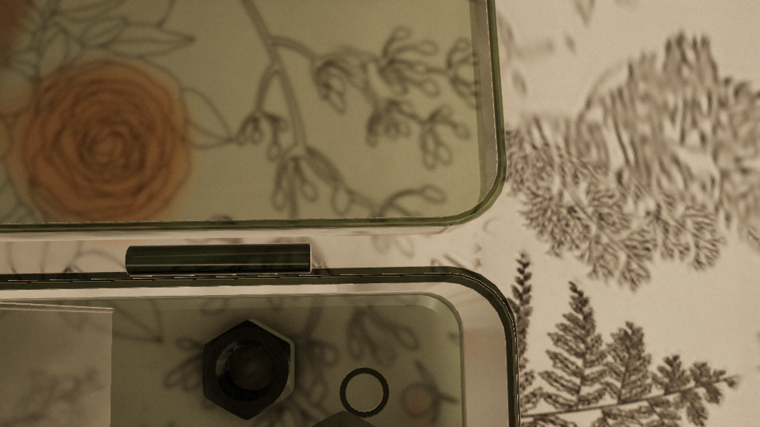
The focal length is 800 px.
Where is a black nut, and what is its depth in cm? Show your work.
Location: (214, 359)
Edge pixels: (248, 320), (248, 419)
Span in pixels = 419 - 320 = 99 px
Physical span ≈ 1.9 cm
Distance = focal length · physical span / span in pixels = 800 · 1.9 / 99 = 15.4 cm
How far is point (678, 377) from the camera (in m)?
0.174
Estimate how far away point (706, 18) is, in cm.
18.3
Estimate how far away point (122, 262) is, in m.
0.174
